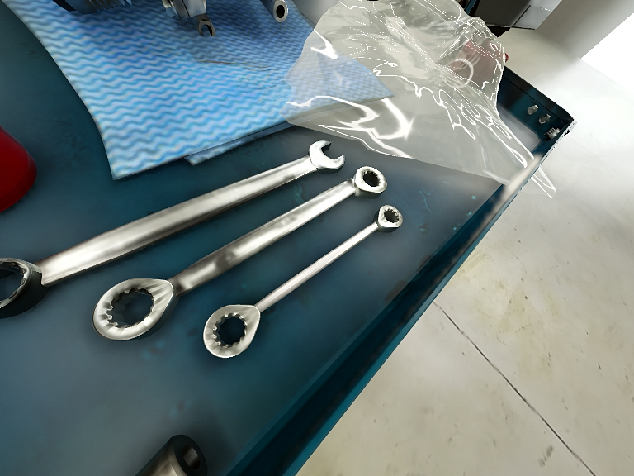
1. How much farther away does the spot at pixel <564, 410> sit than the clear plastic bag at <412, 66>, in centimetres?
72 centimetres.
2. Tell me the distance from the viewpoint to the small silver ring wrench at <394, 216>. In centimetres, please.
13 centimetres.
3. Along the viewing direction, how far away is the silver combination wrench at <157, 226>, in centimetres?
9 centimetres.
4. Tell me which of the silver metal compressor at <196, 11> and the spot at pixel <410, 260> is more distant from the lens.
The silver metal compressor at <196, 11>.
5. Checking: how far is the spot at pixel <158, 321> from my camera right now, in centimetres?
7 centimetres.
6. What is the distance between the camera and the spot at pixel <170, 397>, in centimetres?
7 centimetres.
7. Check which of the spot at pixel <134, 358> and the spot at pixel <429, 192> is farther from the camera.
The spot at pixel <429, 192>.
8. I want to know how far the spot at pixel <272, 365> is from the camera. In centimetres, please.
8 centimetres.
